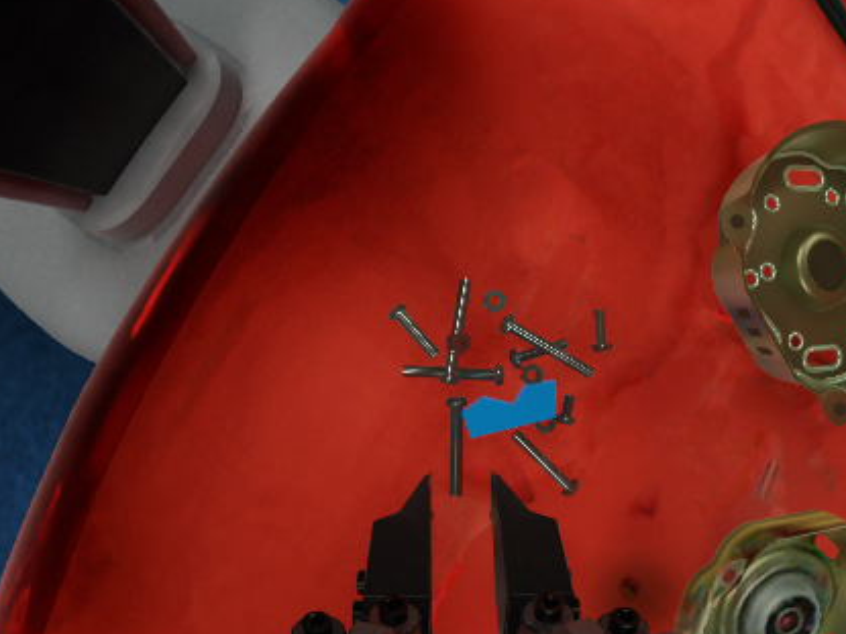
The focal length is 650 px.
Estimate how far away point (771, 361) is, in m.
0.17
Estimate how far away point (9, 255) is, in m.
0.68
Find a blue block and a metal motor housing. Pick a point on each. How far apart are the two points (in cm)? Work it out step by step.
Blue block: pixel (533, 404), depth ≈ 17.9 cm
Metal motor housing: pixel (800, 237), depth ≈ 17.3 cm
Offset across the image ≈ 9.8 cm
Depth offset = 17.9 - 17.3 = 0.6 cm
Straight-line distance = sqrt(offset across the image^2 + depth offset^2) = sqrt(9.8^2 + 0.6^2) = 9.8 cm
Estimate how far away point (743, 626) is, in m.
0.19
